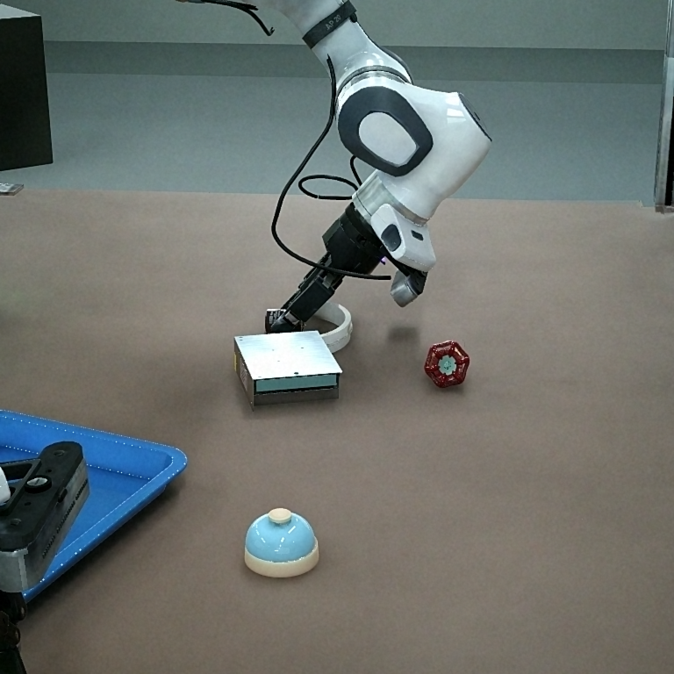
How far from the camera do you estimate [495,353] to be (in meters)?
1.611

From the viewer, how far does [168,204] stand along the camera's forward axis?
222.0 centimetres

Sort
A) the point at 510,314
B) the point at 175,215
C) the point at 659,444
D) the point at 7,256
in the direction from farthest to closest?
the point at 175,215, the point at 7,256, the point at 510,314, the point at 659,444

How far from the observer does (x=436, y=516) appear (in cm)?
123.9

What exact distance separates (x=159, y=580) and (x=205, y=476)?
193 mm

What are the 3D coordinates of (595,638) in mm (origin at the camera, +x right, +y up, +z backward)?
(205, -239, -1057)

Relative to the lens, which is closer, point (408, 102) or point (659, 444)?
point (659, 444)

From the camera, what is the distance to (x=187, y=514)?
4.072 ft

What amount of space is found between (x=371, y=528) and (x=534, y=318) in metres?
0.588

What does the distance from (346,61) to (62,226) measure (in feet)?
2.265

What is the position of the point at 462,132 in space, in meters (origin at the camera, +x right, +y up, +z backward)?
(0.142, 0.233, -1.516)

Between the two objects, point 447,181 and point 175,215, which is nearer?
point 447,181

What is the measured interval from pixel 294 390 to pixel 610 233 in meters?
0.785

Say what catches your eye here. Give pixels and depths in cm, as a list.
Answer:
- blue bell (277, 543): 113.4 cm
- silver metal box (304, 376): 144.9 cm

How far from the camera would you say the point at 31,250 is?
1984 millimetres

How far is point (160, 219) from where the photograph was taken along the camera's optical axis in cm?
213.4

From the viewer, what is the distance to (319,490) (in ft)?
4.220

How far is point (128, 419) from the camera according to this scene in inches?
56.45
